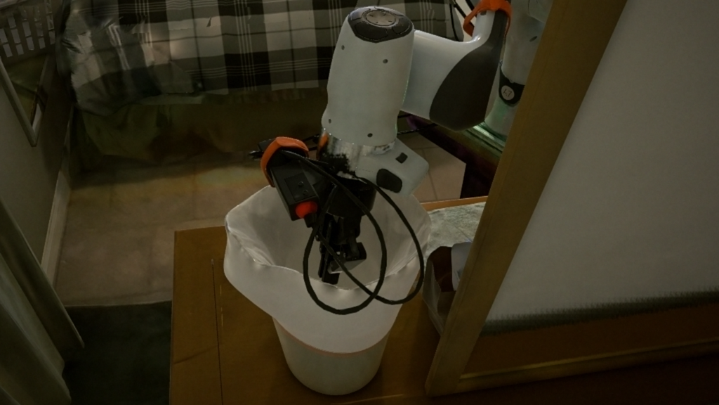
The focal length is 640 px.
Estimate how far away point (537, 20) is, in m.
1.350
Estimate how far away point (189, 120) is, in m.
2.404
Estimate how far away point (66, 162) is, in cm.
246.9
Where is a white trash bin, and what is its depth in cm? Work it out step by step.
Position in the image: (319, 367)
Opposite edges: (285, 355), (379, 365)
Apparent span = √((379 - 285)² + (365 - 355)²) = 95 px
True span ≈ 14.5 cm
Distance = focal length × true span / apparent span = 640 × 14.5 / 95 = 97.7 cm
